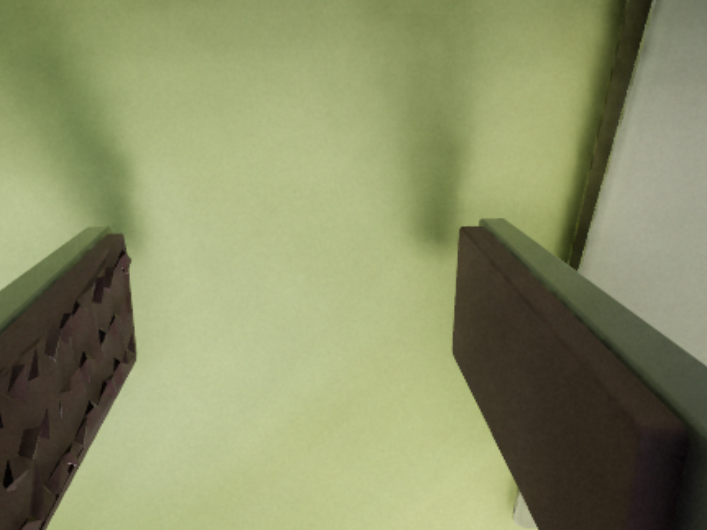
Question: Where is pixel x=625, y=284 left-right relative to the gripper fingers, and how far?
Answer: Right 53 mm

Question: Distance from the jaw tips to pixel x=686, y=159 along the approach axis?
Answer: 6 mm

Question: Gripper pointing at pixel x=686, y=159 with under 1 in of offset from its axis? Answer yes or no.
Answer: No

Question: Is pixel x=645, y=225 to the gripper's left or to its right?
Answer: Right

